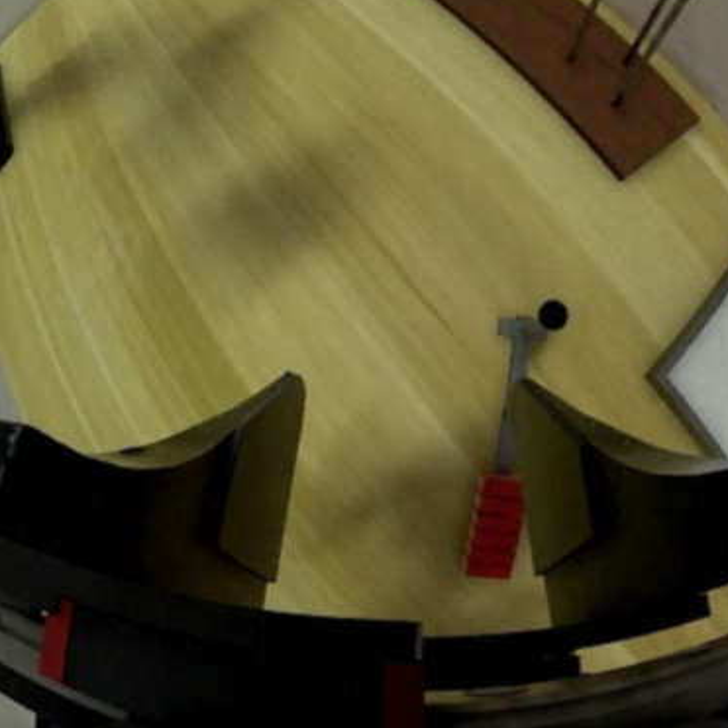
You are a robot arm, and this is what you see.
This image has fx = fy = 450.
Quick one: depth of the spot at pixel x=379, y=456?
The camera is 0.259 metres from the spot at pixel x=379, y=456.
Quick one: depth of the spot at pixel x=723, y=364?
The camera is 0.222 metres from the spot at pixel x=723, y=364.
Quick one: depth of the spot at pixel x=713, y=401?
The camera is 0.223 metres from the spot at pixel x=713, y=401.
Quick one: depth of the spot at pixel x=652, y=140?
The camera is 0.230 metres from the spot at pixel x=652, y=140.
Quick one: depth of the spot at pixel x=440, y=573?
The camera is 0.252 metres from the spot at pixel x=440, y=573.
